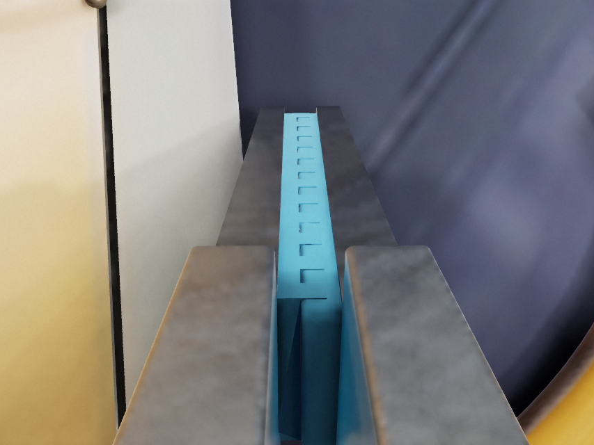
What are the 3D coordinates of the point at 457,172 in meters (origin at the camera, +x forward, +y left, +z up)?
(0.110, -0.033, 0.010)

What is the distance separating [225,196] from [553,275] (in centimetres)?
7.2

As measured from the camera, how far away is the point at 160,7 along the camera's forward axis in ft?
0.28

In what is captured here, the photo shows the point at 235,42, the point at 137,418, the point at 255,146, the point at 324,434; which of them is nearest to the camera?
the point at 137,418

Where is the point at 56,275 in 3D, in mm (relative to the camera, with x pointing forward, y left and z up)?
(75, 33, -7)

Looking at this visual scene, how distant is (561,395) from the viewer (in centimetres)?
9.7

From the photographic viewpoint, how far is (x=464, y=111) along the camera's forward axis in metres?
0.11

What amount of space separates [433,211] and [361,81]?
30 mm

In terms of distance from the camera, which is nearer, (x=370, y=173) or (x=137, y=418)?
(x=137, y=418)

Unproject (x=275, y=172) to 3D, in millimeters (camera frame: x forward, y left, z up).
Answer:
(61, 2, 6)

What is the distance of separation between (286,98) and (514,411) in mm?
75

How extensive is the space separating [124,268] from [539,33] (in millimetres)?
102

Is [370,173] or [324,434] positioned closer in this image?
[324,434]

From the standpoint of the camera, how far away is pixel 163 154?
8.2 centimetres

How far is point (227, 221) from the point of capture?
5.1 cm

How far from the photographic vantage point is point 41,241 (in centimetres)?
7.6

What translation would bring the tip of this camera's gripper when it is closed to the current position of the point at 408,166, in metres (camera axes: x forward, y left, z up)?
(0.021, -0.022, 0.001)

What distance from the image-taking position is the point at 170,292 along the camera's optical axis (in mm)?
79

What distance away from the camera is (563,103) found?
11.9cm

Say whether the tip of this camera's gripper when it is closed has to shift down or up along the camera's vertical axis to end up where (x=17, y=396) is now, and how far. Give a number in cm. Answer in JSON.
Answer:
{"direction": "down", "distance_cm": 3.3}

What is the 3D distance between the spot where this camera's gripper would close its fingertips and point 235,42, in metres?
0.03

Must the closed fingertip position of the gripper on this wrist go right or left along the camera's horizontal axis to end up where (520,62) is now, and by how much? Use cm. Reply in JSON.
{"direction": "right", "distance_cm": 4.8}

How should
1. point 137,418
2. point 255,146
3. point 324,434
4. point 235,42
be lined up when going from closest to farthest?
point 137,418 → point 324,434 → point 255,146 → point 235,42

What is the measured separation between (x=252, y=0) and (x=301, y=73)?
1.7 centimetres

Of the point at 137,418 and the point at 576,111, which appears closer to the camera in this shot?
the point at 137,418

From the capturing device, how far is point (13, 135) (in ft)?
0.25

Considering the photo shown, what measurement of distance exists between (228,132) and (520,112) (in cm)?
6.7
